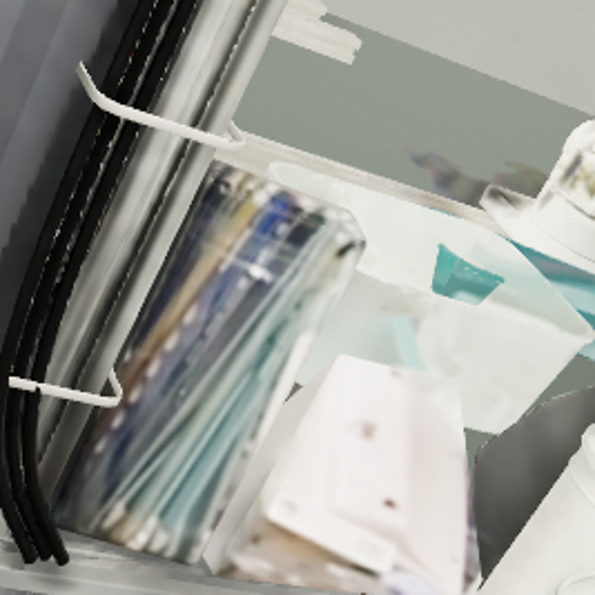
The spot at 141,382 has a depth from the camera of 22.1in.
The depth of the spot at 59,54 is 19.8in.
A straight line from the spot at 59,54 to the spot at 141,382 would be 5.4in long.
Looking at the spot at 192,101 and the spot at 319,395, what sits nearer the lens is the spot at 192,101.
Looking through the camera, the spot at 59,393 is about 21.2in away.
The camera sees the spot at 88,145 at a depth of 19.5in.
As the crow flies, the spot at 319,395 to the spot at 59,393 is 5.8in.
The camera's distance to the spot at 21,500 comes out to 21.5in.
